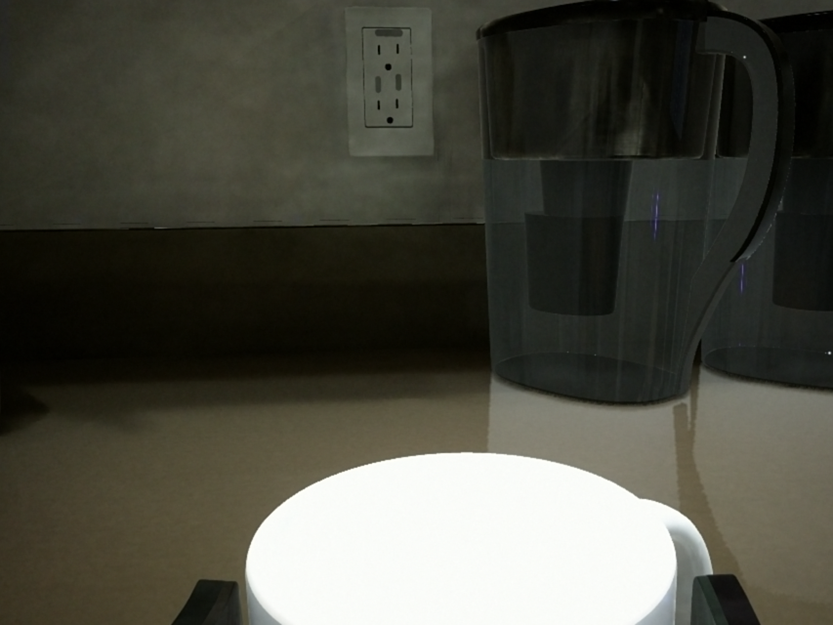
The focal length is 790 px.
The distance from the fingertips to the water pitcher at <595, 278> is 14.5 in.
The gap from the gripper tips to the point at <65, 608> is around 8.4 in.
Measured from the fingertips, the point at <478, 451> is 11.4 in away.
To be level with the point at <693, 568>, the gripper must still advance 1.5 in.
The off-center distance of the point at <693, 568> from the gripper centerline is 2.3 in right.
